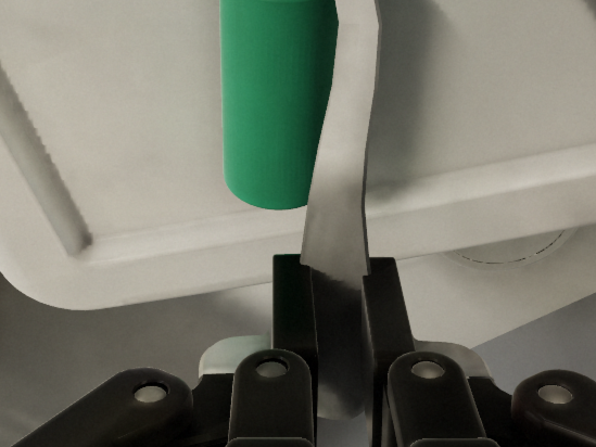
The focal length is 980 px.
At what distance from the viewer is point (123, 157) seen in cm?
26.7

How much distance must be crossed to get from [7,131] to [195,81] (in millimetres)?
52

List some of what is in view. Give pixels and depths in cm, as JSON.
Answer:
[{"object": "metal spoon", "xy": [357, 67], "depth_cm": 17.5}]

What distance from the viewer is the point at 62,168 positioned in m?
0.27

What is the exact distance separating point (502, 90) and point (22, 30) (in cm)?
12.3

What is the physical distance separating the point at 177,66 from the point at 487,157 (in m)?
0.09

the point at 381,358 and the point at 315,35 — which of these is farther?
the point at 315,35

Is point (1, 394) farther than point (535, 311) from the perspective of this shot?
Yes

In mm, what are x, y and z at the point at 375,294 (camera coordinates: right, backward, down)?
(14, -178, 13)

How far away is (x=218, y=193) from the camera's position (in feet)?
0.91

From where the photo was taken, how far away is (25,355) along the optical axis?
50.2 cm

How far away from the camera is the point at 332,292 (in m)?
0.19

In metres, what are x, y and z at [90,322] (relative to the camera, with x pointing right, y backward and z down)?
(-0.102, -0.486, 0.049)

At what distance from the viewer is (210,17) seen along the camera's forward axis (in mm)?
238

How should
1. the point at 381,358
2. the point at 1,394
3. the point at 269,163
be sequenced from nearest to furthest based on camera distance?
1. the point at 381,358
2. the point at 269,163
3. the point at 1,394

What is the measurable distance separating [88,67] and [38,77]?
1.4 centimetres

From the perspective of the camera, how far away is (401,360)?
15.4cm

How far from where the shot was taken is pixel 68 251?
283mm
